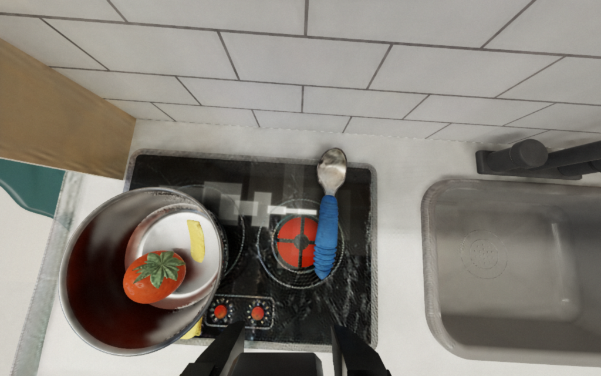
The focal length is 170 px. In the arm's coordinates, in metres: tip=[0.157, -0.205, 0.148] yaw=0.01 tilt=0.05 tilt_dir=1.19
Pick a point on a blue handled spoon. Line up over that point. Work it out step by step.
Blue handled spoon: pixel (328, 225)
Going straight down, the gripper lands at: (292, 291)
Error right in the picture ≈ 0.036 m
Error up in the picture ≈ 0.066 m
Picture right, in the arm's axes = (cos(yaw), sin(yaw)) = (cos(0.01), sin(0.01)) = (1.000, 0.010)
Picture up, in the arm's axes = (-sin(yaw), cos(yaw)) = (-0.010, 1.000)
Move = error right * picture right + error up * picture up = 0.036 * (1.000, 0.010) + 0.066 * (-0.010, 1.000) = (0.035, 0.066) m
New position = tip + move = (0.157, -0.205) + (0.035, 0.066) = (0.192, -0.139) m
Length of the move = sqrt(0.035^2 + 0.066^2) = 0.075 m
Already lined up (within 0.02 m)? 0.075 >= 0.02, so no
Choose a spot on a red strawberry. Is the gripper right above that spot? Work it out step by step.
Red strawberry: pixel (156, 277)
Going straight down, the gripper lands at: (292, 291)
Error right in the picture ≈ -0.106 m
Error up in the picture ≈ 0.028 m
Picture right, in the arm's axes = (cos(yaw), sin(yaw)) = (cos(0.01), sin(0.01)) = (1.000, 0.010)
Picture up, in the arm's axes = (-sin(yaw), cos(yaw)) = (-0.010, 1.000)
Move = error right * picture right + error up * picture up = -0.106 * (1.000, 0.010) + 0.028 * (-0.010, 1.000) = (-0.106, 0.027) m
New position = tip + move = (0.157, -0.205) + (-0.106, 0.027) = (0.051, -0.178) m
Length of the move = sqrt((-0.106)^2 + 0.027^2) = 0.109 m
Lined up (within 0.02 m)? 0.109 >= 0.02, so no
